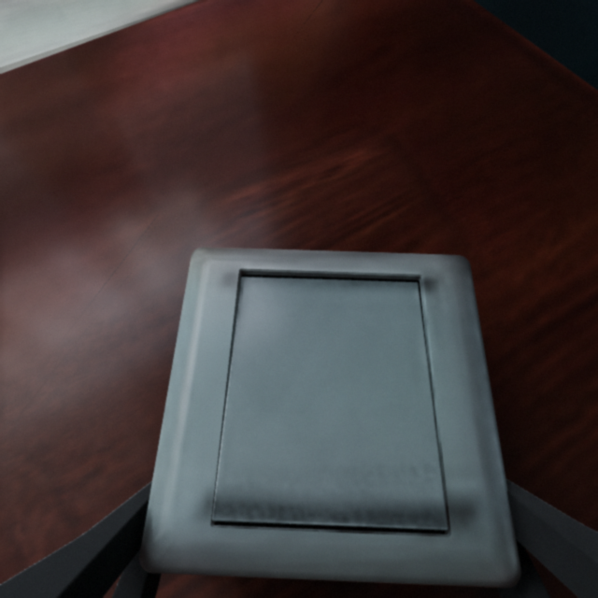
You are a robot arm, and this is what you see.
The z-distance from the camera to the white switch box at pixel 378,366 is 4.4 in.
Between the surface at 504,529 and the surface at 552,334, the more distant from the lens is the surface at 552,334.
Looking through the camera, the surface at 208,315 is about 4.6 in away.
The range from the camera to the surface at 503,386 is 6.7 in.
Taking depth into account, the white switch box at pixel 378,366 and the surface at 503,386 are 3.4 in apart.
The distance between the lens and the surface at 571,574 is 3.1 in.
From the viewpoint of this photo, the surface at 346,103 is 9.4 in away.
